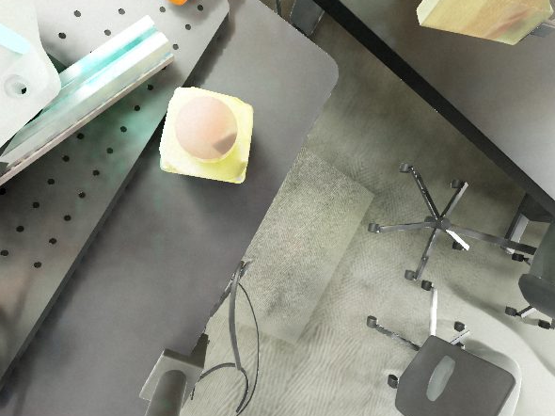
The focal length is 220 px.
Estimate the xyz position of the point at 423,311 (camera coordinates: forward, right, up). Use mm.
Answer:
(1301, 895, -622)

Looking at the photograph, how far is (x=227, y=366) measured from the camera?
1064 mm

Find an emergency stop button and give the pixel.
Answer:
[206,131]

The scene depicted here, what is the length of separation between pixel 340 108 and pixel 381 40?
817mm

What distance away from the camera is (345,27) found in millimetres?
343

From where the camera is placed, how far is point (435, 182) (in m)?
1.246

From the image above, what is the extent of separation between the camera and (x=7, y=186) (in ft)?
0.674

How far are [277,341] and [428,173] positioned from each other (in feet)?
4.109

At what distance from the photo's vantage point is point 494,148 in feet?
1.311

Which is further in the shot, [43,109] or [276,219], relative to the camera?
[276,219]

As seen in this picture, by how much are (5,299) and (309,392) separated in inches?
54.62

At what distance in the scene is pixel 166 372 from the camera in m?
0.248

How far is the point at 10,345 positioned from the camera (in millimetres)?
216

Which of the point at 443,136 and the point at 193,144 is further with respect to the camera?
the point at 443,136

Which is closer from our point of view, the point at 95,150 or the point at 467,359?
the point at 95,150

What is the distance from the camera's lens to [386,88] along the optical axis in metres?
1.133

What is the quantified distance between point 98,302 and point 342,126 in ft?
3.736

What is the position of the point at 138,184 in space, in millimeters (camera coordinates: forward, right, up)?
(238, -148, 26)
